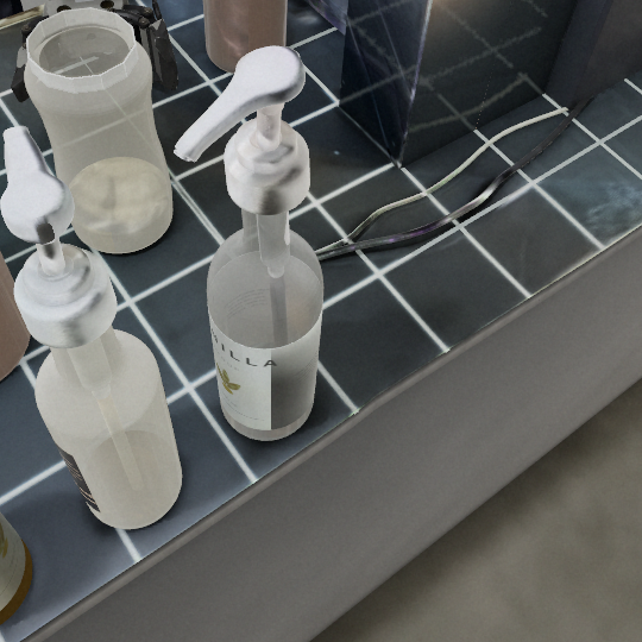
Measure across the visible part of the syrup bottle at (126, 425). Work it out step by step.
Physical size ≈ 6.8 cm
Edge pixels: (59, 451), (168, 410)
Apparent size = √((168 - 59)² + (451 - 410)²) = 116 px
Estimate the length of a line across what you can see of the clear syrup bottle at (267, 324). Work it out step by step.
Physical size ≈ 7.1 cm
Edge pixels: (210, 324), (320, 324)
Apparent size = 320 - 210 = 110 px
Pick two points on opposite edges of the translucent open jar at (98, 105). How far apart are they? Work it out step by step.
Physical size ≈ 21.3 cm
Edge pixels: (66, 10), (146, 247)
Apparent size = √((146 - 66)² + (247 - 10)²) = 250 px
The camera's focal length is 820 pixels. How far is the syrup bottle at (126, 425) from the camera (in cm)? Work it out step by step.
Distance from the camera = focal length · physical size / apparent size = 820 · 6.8 / 116 = 48.1 cm
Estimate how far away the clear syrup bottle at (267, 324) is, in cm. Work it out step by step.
Distance from the camera = focal length · physical size / apparent size = 820 · 7.1 / 110 = 52.9 cm
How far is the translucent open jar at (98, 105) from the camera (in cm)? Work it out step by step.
Distance from the camera = focal length · physical size / apparent size = 820 · 21.3 / 250 = 69.9 cm
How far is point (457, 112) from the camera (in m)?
0.819
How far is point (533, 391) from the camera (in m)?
1.140
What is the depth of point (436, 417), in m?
0.895
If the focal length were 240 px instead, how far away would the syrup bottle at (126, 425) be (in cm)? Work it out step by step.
Distance from the camera = focal length · physical size / apparent size = 240 · 6.8 / 116 = 14.1 cm
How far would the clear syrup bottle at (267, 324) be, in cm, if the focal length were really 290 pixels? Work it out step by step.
Distance from the camera = focal length · physical size / apparent size = 290 · 7.1 / 110 = 18.7 cm
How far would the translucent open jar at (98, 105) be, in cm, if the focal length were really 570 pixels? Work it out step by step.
Distance from the camera = focal length · physical size / apparent size = 570 · 21.3 / 250 = 48.6 cm
